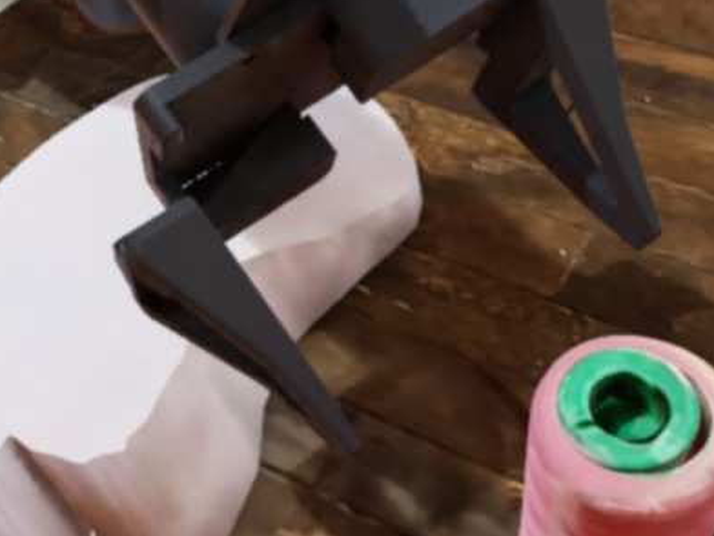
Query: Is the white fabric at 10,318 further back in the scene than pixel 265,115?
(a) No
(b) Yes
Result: b
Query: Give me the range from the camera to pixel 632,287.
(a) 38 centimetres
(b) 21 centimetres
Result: a
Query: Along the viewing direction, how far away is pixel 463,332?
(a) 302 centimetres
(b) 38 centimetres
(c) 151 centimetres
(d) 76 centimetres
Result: b
